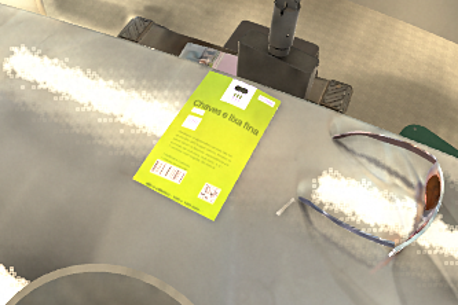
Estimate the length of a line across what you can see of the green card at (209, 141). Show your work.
Actual size ≈ 11.2 cm
Edge pixels: (172, 120), (246, 162)
Size in pixels = √((246 − 172)² + (162 − 120)²) = 85 px
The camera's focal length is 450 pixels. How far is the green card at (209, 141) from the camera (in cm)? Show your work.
Depth = focal length × actual size / size in pixels = 450 × 11.2 / 85 = 59.3 cm
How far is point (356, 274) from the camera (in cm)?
50.1
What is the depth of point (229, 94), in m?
0.59
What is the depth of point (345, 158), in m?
0.57
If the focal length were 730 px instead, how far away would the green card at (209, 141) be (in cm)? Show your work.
Depth = focal length × actual size / size in pixels = 730 × 11.2 / 85 = 96.2 cm
